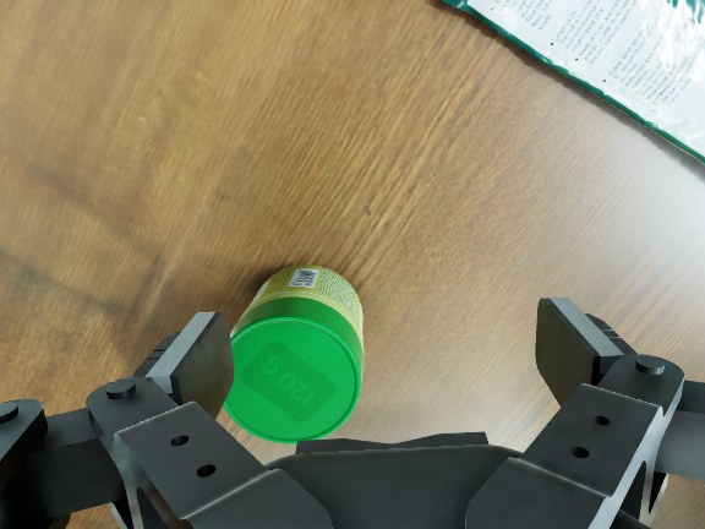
[request] Quick one: depth of the green lidded jar at (310, 278)? Measure in inches. Return JSON.
[reply] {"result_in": 11.2}
[request] does the surface at (140, 279) sit further than 20 inches away from the lens
Return JSON.
[reply] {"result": false}
[request] What's the range from the camera to the surface at (214, 296)? Measure in inches. Return JSON.
[reply] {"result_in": 12.7}
[request] Is the surface at (96, 393) less than 7 inches from the camera? Return JSON.
[reply] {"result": true}
[request] The surface at (643, 419) nearer to the lens than the surface at (677, 271)? Return JSON.
[reply] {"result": true}
[request] What's the spatial distance between the surface at (96, 393) and the surface at (621, 382)? Measure in inches. Return JSON.
[reply] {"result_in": 3.9}
[request] between the surface at (621, 382) and the surface at (38, 263) which is further from camera
Return JSON.
[reply] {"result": "surface at (38, 263)"}
